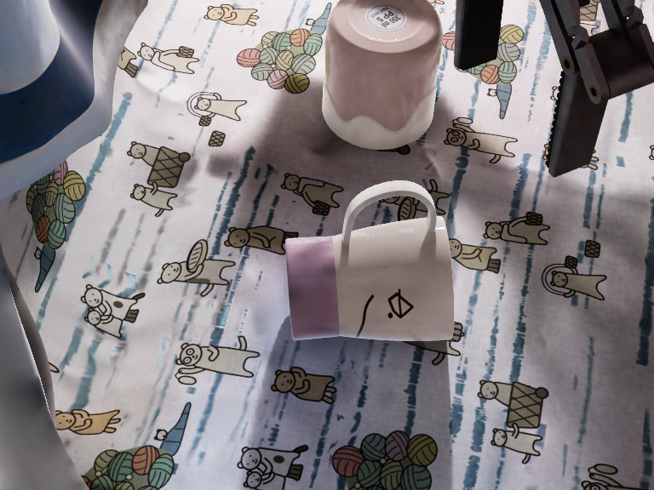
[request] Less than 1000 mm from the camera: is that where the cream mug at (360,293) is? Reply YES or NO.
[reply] YES.
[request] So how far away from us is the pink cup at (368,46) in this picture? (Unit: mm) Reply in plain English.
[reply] 933 mm or so.
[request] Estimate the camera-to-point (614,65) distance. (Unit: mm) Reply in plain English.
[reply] The depth is 553 mm.
